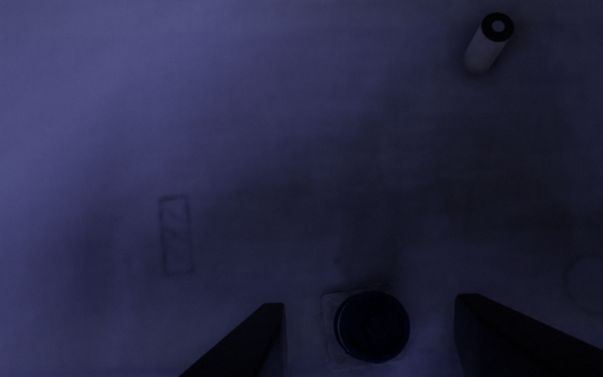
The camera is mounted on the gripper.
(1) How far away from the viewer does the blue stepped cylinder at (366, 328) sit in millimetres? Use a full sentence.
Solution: From where the picture was taken, the blue stepped cylinder at (366, 328) is about 105 mm away.
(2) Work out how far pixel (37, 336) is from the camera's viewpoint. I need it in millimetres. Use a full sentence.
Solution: The camera is separated from pixel (37, 336) by 132 mm.
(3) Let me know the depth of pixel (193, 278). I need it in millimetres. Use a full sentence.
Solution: The distance from the camera to pixel (193, 278) is 134 mm.
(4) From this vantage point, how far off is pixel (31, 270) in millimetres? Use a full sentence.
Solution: From the viewpoint of this photo, pixel (31, 270) is 135 mm away.
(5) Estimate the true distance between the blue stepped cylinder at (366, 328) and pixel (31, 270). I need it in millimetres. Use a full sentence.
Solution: Pixel (31, 270) lies at a distance from the blue stepped cylinder at (366, 328) of about 84 mm.
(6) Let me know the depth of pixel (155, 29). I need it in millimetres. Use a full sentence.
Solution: Pixel (155, 29) has a depth from the camera of 151 mm.
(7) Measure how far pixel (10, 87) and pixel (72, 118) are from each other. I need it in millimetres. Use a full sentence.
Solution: A string stretched from pixel (10, 87) to pixel (72, 118) would measure 19 mm.
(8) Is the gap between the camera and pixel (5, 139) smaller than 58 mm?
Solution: Nope.
